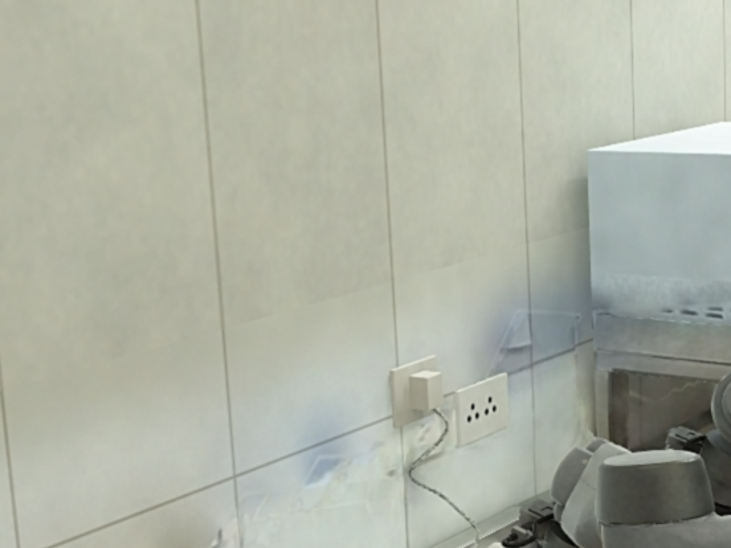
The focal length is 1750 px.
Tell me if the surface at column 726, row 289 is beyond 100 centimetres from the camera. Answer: Yes.
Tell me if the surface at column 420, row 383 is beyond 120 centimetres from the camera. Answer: Yes.
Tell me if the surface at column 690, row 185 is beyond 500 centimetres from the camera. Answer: No.
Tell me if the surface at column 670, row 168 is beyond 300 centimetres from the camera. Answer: No.
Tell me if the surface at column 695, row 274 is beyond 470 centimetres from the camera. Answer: No.
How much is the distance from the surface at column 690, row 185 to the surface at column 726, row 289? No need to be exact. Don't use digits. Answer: Fourteen centimetres.
